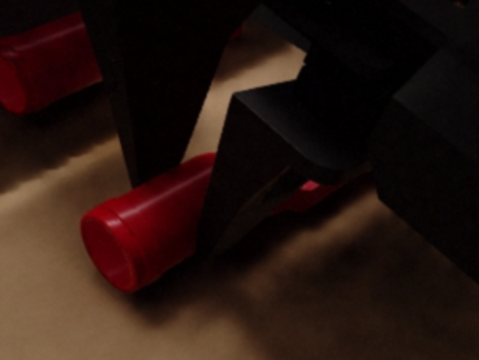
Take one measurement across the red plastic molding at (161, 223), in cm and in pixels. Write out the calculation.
Real span: about 2.5 cm
Opposite edges: (142, 185), (180, 261)
Span in pixels = sqrt((180 - 142)^2 + (261 - 185)^2) = 85 px
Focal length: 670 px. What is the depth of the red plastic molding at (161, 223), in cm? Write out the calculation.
Distance from the camera = focal length * real span / span in pixels = 670 * 2.5 / 85 = 19.7 cm
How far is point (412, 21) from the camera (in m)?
0.15
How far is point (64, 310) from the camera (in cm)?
19.1
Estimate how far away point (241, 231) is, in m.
0.20
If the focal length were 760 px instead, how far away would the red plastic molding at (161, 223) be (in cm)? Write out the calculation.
Distance from the camera = focal length * real span / span in pixels = 760 * 2.5 / 85 = 22.4 cm
